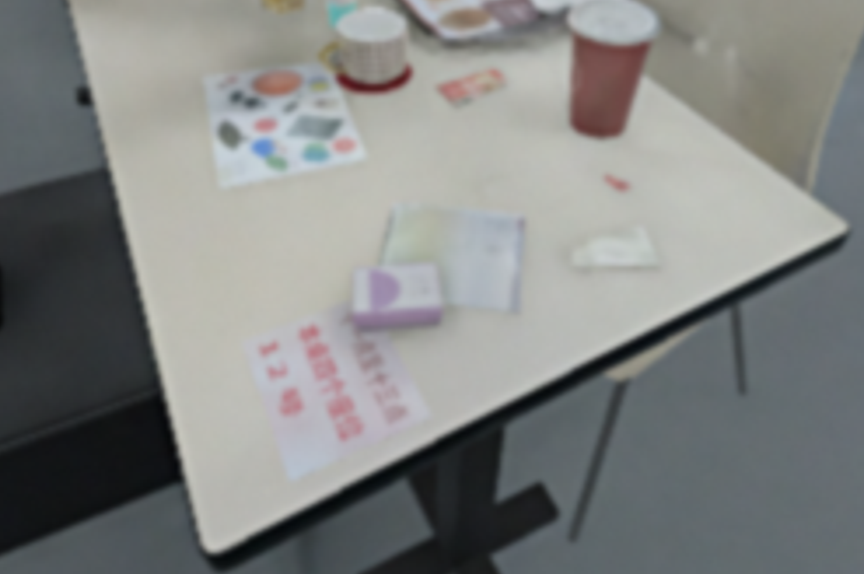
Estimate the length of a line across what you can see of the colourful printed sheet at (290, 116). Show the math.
Real size ≈ 14.2 cm
Edge pixels: (213, 132), (345, 106)
Apparent size = sqrt((345 - 213)^2 + (132 - 106)^2) = 135 px
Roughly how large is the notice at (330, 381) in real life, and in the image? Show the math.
Real size ≈ 10.2 cm
Edge pixels: (266, 411), (398, 351)
Apparent size = sqrt((398 - 266)^2 + (411 - 351)^2) = 145 px
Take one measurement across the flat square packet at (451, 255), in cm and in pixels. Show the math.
Real size ≈ 12.0 cm
Edge pixels: (381, 248), (520, 263)
Apparent size = sqrt((520 - 381)^2 + (263 - 248)^2) = 140 px
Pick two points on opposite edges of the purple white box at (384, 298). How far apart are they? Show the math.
Real size ≈ 6.8 cm
Edge pixels: (350, 301), (440, 294)
Apparent size = sqrt((440 - 350)^2 + (301 - 294)^2) = 90 px
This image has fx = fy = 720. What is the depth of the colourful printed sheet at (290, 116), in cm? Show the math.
Depth = focal length * real size / apparent size = 720 * 14.2 / 135 = 75.7 cm
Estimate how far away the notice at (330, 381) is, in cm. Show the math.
Depth = focal length * real size / apparent size = 720 * 10.2 / 145 = 50.6 cm
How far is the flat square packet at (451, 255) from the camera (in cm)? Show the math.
Depth = focal length * real size / apparent size = 720 * 12.0 / 140 = 61.7 cm
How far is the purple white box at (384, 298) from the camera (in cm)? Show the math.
Depth = focal length * real size / apparent size = 720 * 6.8 / 90 = 54.4 cm
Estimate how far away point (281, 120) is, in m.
0.770
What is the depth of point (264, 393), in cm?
51.2
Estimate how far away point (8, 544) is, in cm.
102.8
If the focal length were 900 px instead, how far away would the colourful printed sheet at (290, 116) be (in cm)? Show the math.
Depth = focal length * real size / apparent size = 900 * 14.2 / 135 = 94.7 cm
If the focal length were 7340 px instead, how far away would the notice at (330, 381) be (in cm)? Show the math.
Depth = focal length * real size / apparent size = 7340 * 10.2 / 145 = 516.3 cm
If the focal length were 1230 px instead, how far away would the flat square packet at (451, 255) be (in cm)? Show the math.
Depth = focal length * real size / apparent size = 1230 * 12.0 / 140 = 105.4 cm
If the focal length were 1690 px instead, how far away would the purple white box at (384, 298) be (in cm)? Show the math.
Depth = focal length * real size / apparent size = 1690 * 6.8 / 90 = 127.7 cm
